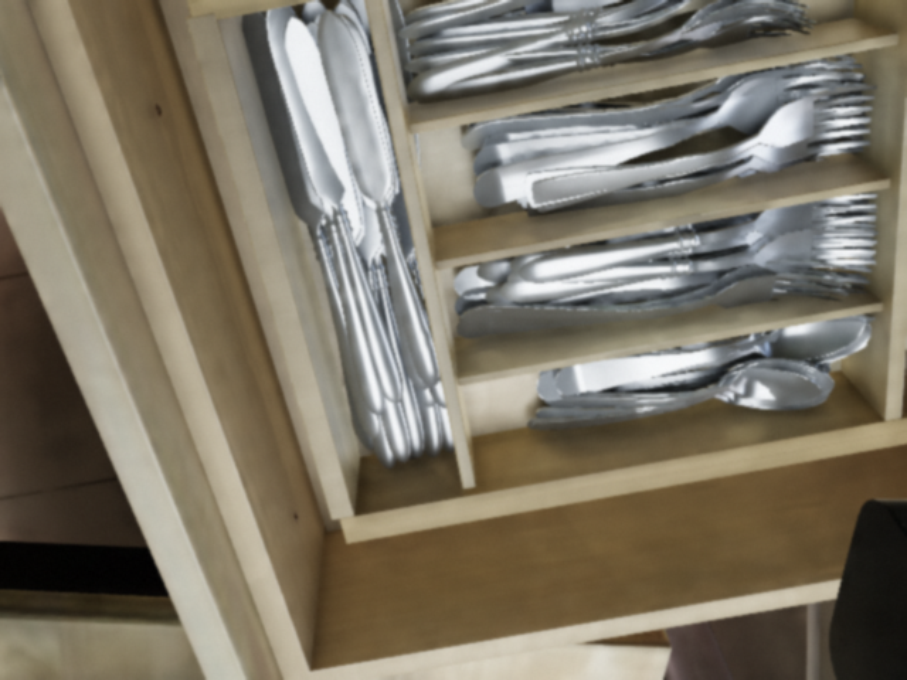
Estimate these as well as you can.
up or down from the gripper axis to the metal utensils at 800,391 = down
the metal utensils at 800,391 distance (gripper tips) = 438 millimetres
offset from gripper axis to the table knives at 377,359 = left: 37 millimetres / down: 171 millimetres
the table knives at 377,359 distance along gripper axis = 340 millimetres
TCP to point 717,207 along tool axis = 333 millimetres
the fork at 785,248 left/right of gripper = right
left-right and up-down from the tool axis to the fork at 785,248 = right: 176 millimetres / down: 111 millimetres
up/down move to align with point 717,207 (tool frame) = down: 83 millimetres
